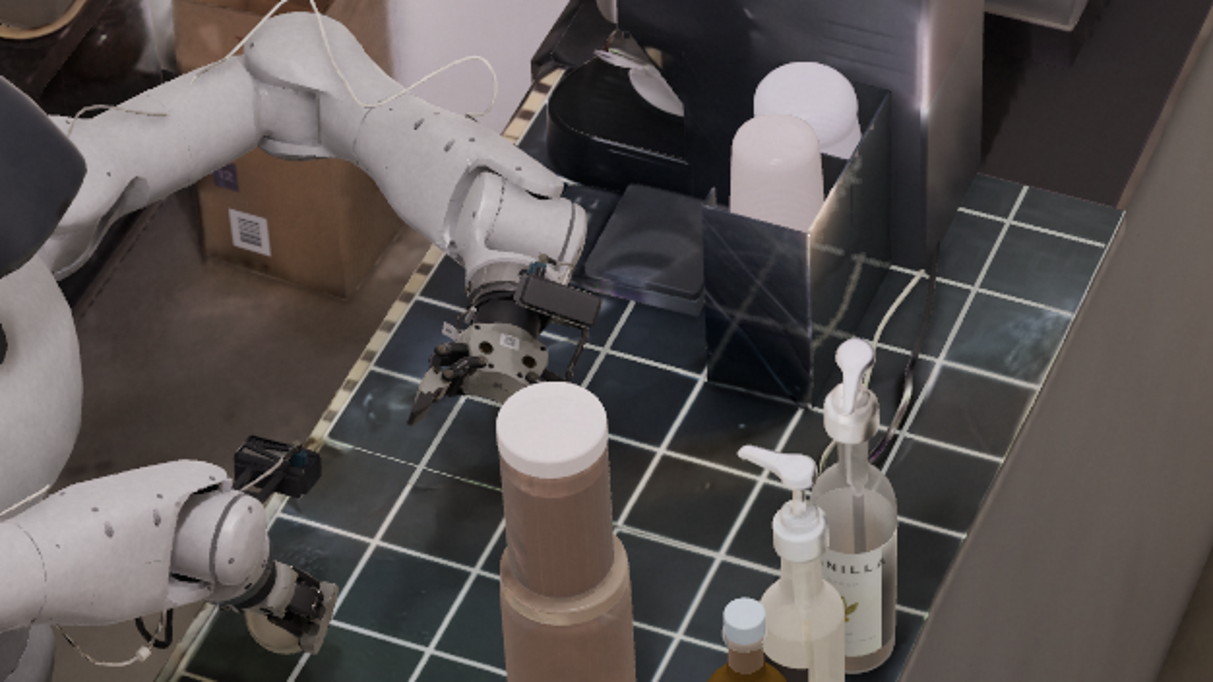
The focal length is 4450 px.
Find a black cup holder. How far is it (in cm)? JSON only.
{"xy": [808, 291], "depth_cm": 399.3}
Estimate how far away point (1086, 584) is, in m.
4.594
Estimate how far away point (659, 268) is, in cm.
419.7
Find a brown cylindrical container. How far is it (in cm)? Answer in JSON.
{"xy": [541, 547], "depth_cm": 360.1}
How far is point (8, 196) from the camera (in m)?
3.460
